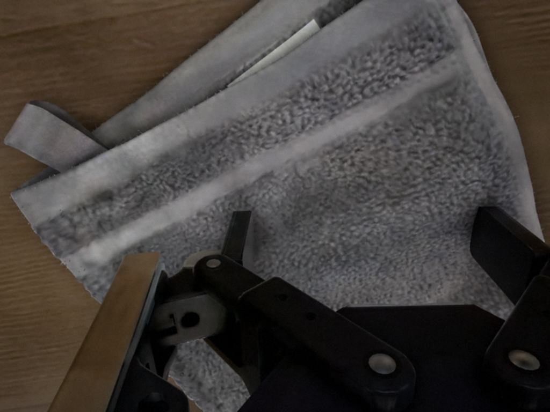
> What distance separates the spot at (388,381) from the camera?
6.7 centimeters.
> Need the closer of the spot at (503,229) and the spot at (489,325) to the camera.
The spot at (489,325).
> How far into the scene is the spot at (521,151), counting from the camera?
14.1 centimeters.
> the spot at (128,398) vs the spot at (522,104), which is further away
The spot at (522,104).
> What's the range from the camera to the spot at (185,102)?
15.4 centimeters.
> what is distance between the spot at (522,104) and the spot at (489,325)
10.9 centimeters.
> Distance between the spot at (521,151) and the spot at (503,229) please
3.1 centimeters.
